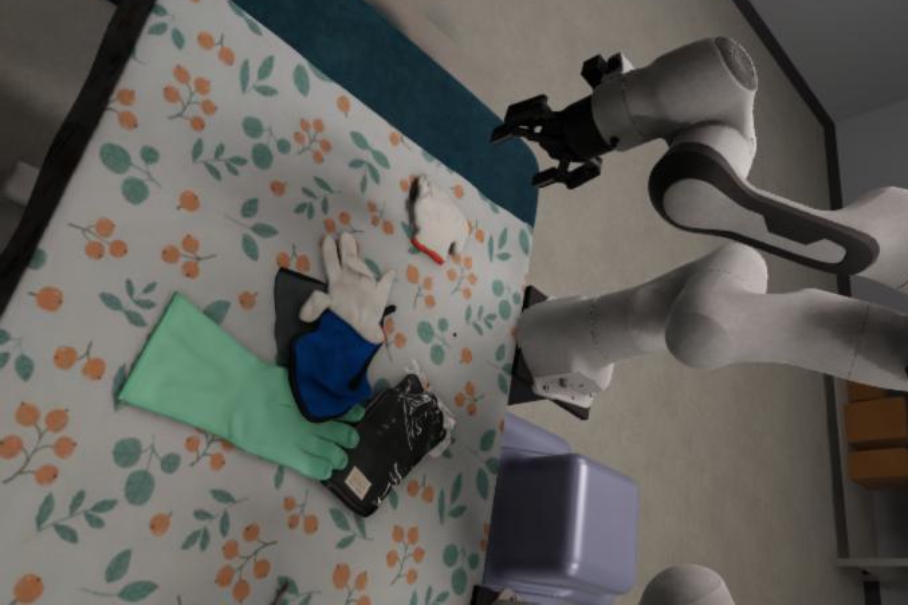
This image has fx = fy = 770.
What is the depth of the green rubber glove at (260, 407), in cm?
90.9
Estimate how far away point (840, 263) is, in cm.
84.3
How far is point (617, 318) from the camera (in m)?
1.174
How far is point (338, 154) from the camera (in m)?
1.082
